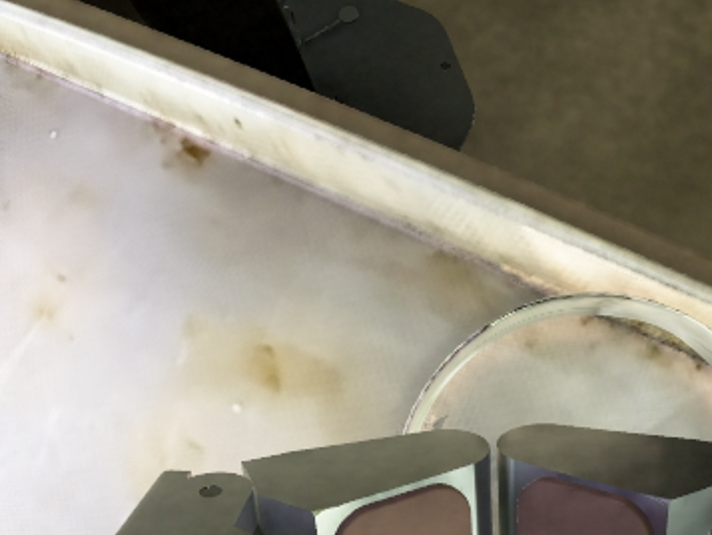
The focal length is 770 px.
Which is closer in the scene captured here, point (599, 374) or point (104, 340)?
point (599, 374)

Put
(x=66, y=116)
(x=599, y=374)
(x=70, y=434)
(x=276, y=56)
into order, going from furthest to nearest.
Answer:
(x=276, y=56)
(x=66, y=116)
(x=70, y=434)
(x=599, y=374)

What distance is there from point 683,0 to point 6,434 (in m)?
1.340

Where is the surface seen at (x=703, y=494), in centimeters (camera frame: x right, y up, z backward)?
(6.5, -4.4, -13.3)

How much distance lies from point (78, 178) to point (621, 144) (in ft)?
3.529

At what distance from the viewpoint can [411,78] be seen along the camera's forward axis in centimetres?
101.6

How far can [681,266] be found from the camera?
25.4cm

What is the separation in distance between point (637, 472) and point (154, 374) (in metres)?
0.180

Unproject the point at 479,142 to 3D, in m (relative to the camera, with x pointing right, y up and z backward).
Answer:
(0.201, 0.205, -1.246)

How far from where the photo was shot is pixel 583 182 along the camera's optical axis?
1.200 m

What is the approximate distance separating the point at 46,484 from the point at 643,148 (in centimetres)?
113.5

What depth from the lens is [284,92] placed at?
30.0cm

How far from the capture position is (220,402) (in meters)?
0.263

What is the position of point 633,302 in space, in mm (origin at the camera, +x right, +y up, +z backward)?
(84, -11, -223)

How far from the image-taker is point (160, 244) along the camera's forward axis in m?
0.281

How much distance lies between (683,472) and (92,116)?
0.842 feet

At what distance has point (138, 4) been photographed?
23.28 inches

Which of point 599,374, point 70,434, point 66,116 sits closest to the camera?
point 599,374

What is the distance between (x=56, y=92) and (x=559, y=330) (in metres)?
0.225

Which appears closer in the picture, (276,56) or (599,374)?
(599,374)

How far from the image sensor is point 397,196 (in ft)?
0.838

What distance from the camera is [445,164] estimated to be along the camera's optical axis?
27.9 centimetres

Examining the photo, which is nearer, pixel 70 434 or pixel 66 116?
pixel 70 434
